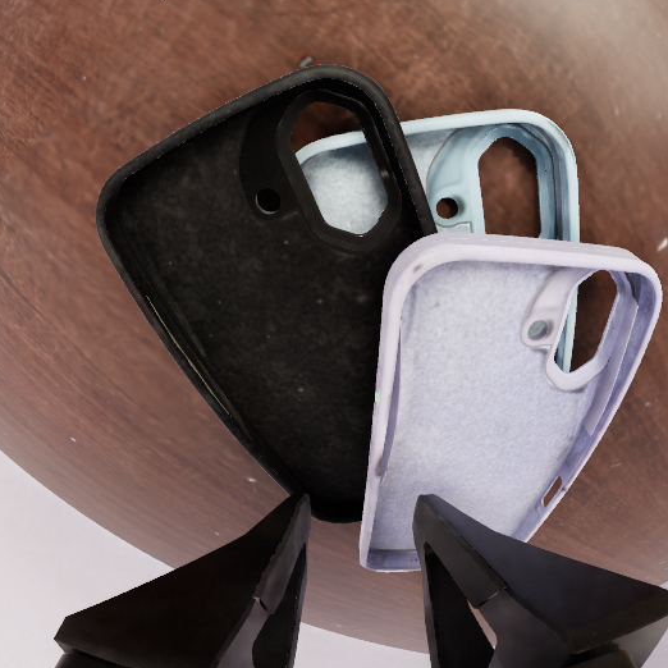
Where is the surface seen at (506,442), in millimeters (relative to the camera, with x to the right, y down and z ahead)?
(55, 35, 117)

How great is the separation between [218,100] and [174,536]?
28.4 centimetres

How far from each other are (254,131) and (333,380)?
7.2 cm

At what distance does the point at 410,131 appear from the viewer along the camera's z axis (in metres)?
0.08

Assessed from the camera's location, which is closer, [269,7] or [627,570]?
[269,7]

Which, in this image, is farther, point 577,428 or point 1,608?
point 1,608

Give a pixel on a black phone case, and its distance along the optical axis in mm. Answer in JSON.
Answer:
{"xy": [196, 224], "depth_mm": 92}

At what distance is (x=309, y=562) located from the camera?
0.24 metres

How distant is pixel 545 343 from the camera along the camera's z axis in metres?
0.10

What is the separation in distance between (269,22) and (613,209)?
10.9 centimetres

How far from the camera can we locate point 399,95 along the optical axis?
3.43 inches

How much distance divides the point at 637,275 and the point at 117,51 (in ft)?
0.54

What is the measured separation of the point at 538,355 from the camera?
0.320 ft

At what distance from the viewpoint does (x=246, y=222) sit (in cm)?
9.2

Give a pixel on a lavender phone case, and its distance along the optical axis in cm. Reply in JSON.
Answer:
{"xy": [504, 451], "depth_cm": 11.9}

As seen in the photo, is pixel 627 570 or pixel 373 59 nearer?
pixel 373 59

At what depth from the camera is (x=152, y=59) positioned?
8.7 cm

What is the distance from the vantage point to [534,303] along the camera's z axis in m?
0.09

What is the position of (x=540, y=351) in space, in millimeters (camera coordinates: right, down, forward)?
(56, 5, 97)
